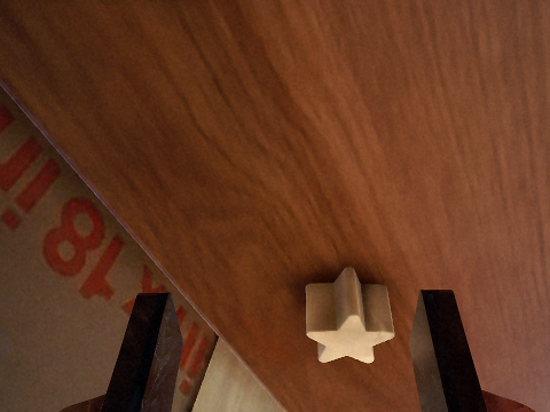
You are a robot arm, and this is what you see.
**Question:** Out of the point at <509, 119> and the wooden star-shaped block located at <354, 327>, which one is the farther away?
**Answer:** Probably the wooden star-shaped block located at <354, 327>.

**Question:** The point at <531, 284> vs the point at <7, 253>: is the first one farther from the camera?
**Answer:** yes

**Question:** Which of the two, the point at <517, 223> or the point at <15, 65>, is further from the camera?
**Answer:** The point at <517, 223>, it's more distant.

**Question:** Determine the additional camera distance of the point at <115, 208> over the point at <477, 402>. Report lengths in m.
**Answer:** Roughly 0.103 metres.

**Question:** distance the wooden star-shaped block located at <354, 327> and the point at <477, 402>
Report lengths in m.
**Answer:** Looks like 0.107 metres.

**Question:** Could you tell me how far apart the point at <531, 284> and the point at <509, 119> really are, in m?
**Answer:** The distance is about 0.090 metres.

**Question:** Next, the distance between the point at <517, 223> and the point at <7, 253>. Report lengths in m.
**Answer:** It's about 0.186 metres.

